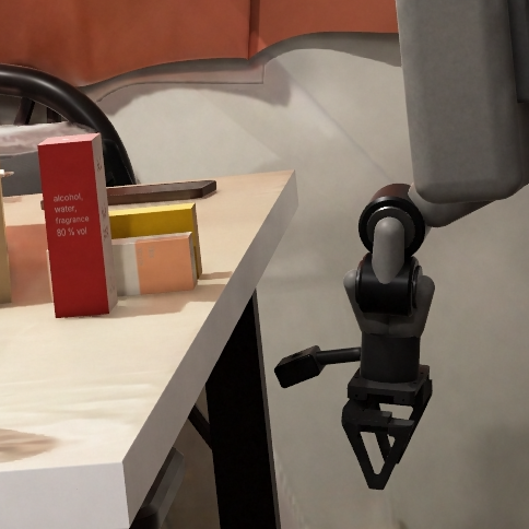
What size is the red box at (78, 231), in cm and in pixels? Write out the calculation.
Actual size ≈ 14.0 cm
Edge pixels: (68, 135), (87, 315)
Apparent size = √((87 − 68)² + (315 − 135)²) = 181 px
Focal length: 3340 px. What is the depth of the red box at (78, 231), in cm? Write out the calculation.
Distance = focal length × actual size ÷ apparent size = 3340 × 14.0 ÷ 181 = 258.3 cm
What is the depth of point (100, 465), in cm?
195.4
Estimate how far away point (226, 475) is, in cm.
351.2
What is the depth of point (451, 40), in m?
2.81
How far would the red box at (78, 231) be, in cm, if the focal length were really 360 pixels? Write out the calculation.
Distance = focal length × actual size ÷ apparent size = 360 × 14.0 ÷ 181 = 27.8 cm
